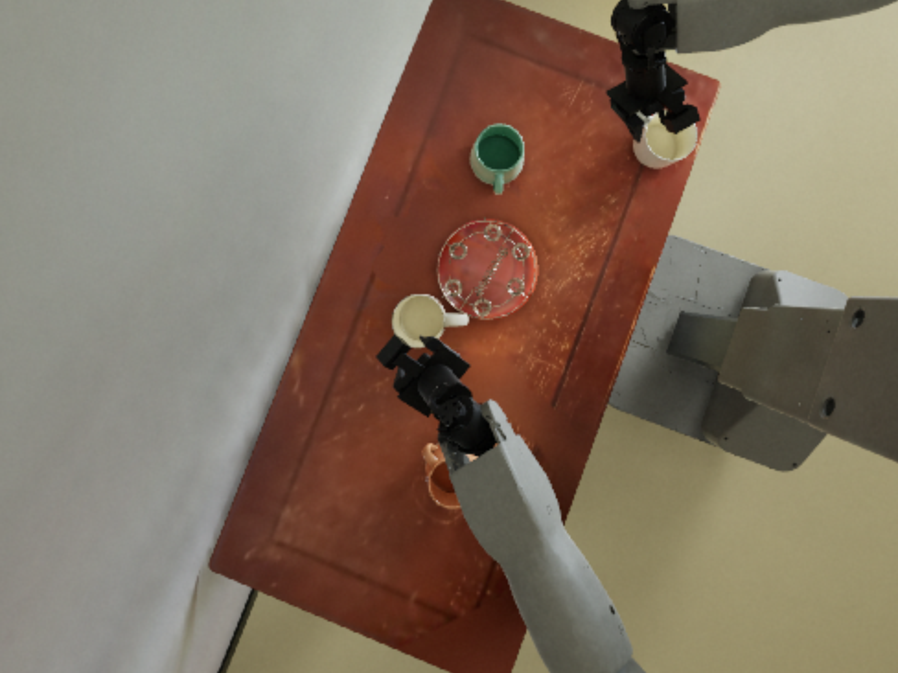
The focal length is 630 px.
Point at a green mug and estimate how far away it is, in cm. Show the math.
Location: (501, 160)
Endpoints: (477, 176), (519, 134)
Span in the image = √((519 - 477)² + (176 - 134)²) = 59 px
True span ≈ 10.7 cm
Depth = focal length × true span / span in the image = 630 × 10.7 / 59 = 114.3 cm
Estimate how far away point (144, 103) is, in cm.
45.7
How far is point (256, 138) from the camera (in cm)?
66.8
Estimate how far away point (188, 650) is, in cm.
131.3
